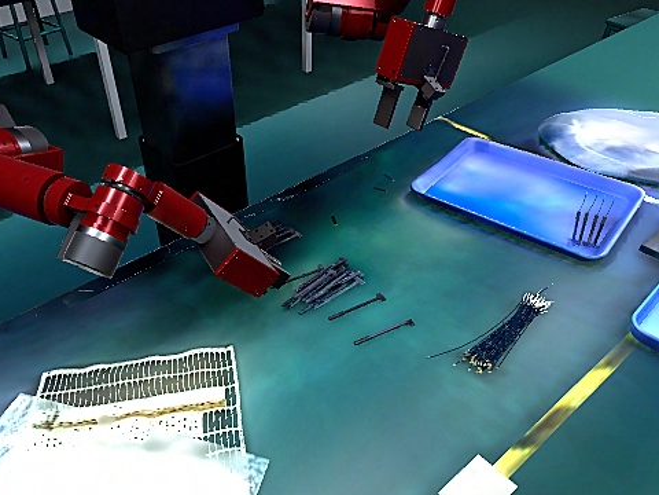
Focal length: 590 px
Operator: For this image, determine the depth of the point at (x=272, y=219).
Robot: Somewhere near 1.021 meters.
Operator: What depth does the camera see the blue tray near (x=479, y=183) at?
Robot: About 1.113 meters from the camera.
Operator: Give me the depth of the white basket near (x=81, y=420).
Robot: 0.688 meters from the camera.
Operator: Depth reading at the point at (x=214, y=0)?
Robot: The camera is 0.983 meters from the point at (x=214, y=0).
Operator: camera to the point at (x=109, y=179) distance pls
Robot: The point at (x=109, y=179) sits about 0.637 meters away.
Operator: Which is the more distant of the point at (x=337, y=151) and the point at (x=440, y=393)?
Robot: the point at (x=337, y=151)
